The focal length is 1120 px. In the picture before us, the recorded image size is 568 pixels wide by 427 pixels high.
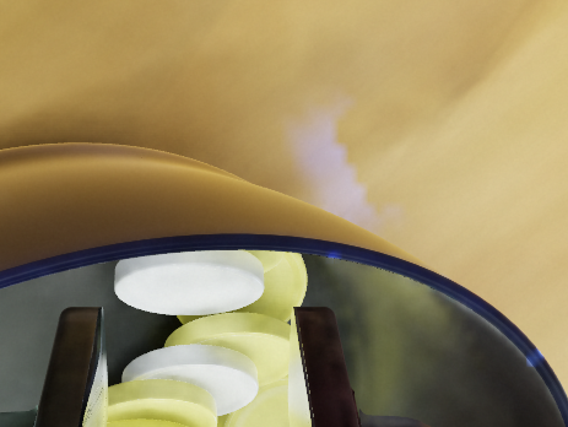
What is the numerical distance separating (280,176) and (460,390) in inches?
2.08

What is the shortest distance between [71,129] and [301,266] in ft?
0.166

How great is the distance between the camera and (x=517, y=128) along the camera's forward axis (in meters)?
0.237

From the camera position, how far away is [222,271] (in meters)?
0.190

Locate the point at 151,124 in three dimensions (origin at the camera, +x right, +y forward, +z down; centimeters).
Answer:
(-2.4, 20.1, -1.6)

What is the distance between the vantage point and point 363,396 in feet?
0.783

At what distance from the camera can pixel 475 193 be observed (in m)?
0.241

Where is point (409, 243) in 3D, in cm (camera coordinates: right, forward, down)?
(2.6, 24.1, 0.6)

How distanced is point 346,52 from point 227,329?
5.6cm

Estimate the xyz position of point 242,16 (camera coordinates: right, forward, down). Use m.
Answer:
(-0.007, 0.198, -0.034)

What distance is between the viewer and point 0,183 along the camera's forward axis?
157 millimetres

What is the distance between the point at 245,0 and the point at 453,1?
43 mm

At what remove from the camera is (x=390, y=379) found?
0.227m

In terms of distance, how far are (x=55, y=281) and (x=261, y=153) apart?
0.046 m

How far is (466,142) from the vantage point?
0.765 feet

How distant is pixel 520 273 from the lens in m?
0.259

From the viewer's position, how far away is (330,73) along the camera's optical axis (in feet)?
0.693
